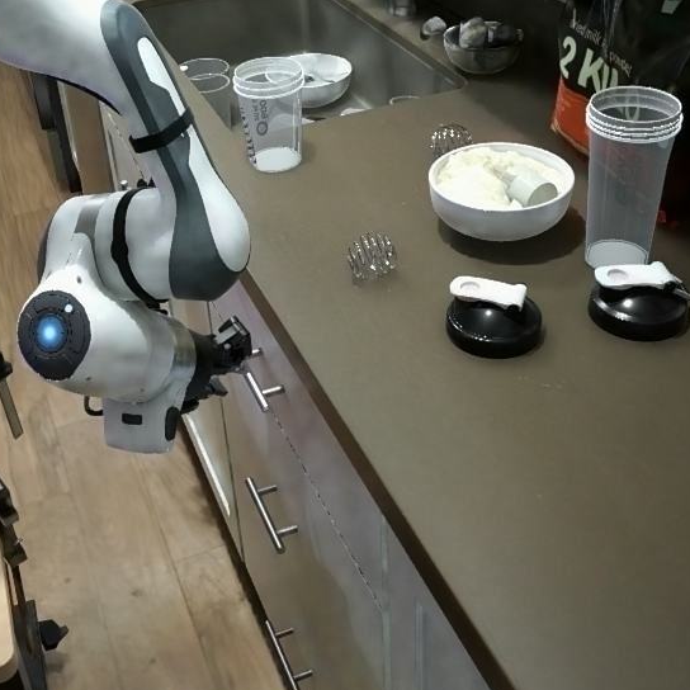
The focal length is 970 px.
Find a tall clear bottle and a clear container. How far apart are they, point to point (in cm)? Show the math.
Tall clear bottle: pixel (648, 117), depth ≈ 102.9 cm
Clear container: pixel (270, 151), depth ≈ 129.4 cm
Offset in the image plane ≈ 40.5 cm
Depth offset = 129.4 − 102.9 = 26.5 cm
Distance = √(offset in the image plane² + depth offset²) = √(40.5² + 26.5²) = 48.4 cm
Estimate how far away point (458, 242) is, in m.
1.133
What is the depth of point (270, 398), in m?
1.201
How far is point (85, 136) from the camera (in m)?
2.511
